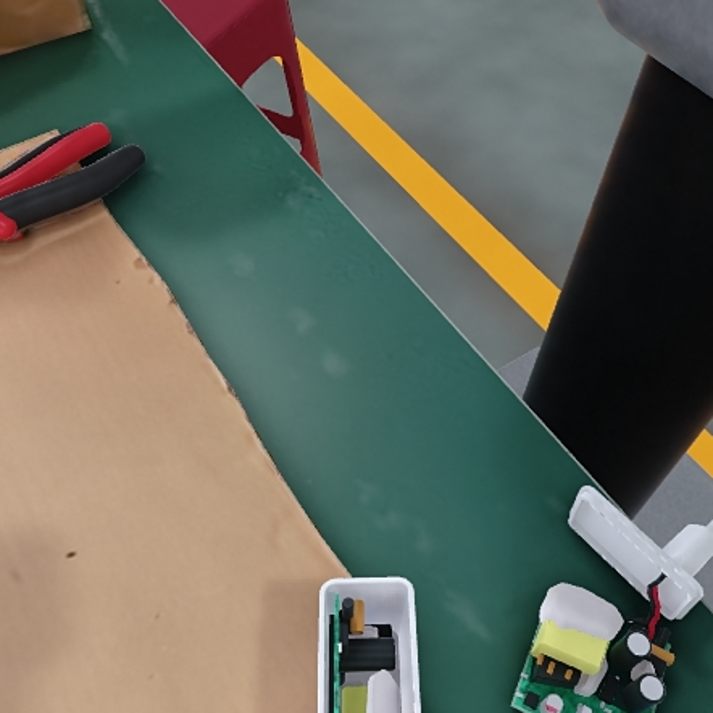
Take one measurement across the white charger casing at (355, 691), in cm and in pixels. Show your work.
Real size ≈ 3.0 cm
Edge pixels: (318, 691), (419, 691)
Size in the image = 419 − 318 = 101 px
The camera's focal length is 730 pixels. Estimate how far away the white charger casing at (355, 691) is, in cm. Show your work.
Distance = focal length × real size / size in the image = 730 × 3.0 / 101 = 21.7 cm
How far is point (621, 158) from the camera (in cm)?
36.9
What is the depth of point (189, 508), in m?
0.303
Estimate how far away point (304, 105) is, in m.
1.302
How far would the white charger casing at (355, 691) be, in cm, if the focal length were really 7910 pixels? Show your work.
Distance = focal length × real size / size in the image = 7910 × 3.0 / 101 = 235.0 cm
